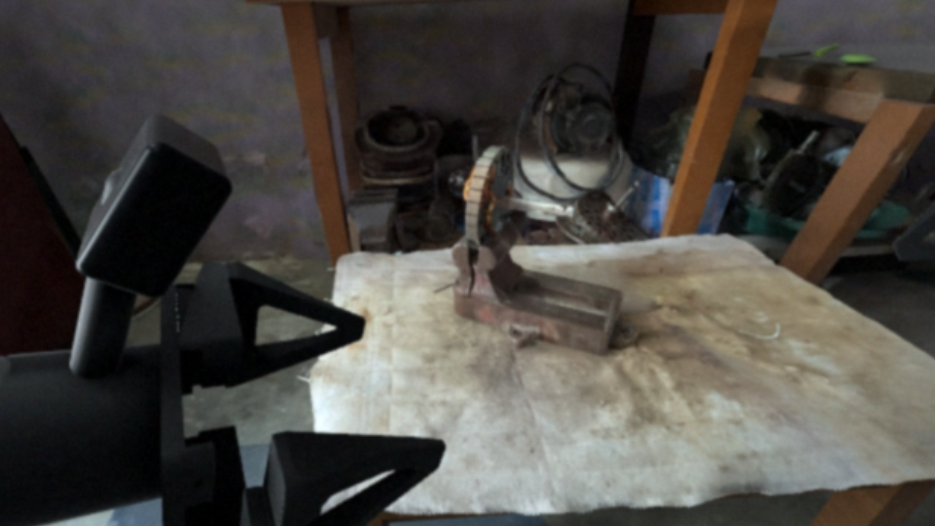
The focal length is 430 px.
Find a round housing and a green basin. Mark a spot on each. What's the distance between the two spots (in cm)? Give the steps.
Round housing: pixel (417, 141), depth ≈ 114.1 cm
Green basin: pixel (755, 217), depth ≈ 113.4 cm
Gap in the image plane ≈ 90.5 cm
Depth gap = 114.1 - 113.4 = 0.7 cm
Distance = √(gap in the image plane² + depth gap²) = √(90.5² + 0.7²) = 90.5 cm
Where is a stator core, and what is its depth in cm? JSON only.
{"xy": [479, 217], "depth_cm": 58.0}
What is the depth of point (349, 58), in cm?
116.9
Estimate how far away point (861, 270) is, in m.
1.36
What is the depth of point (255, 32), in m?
1.22
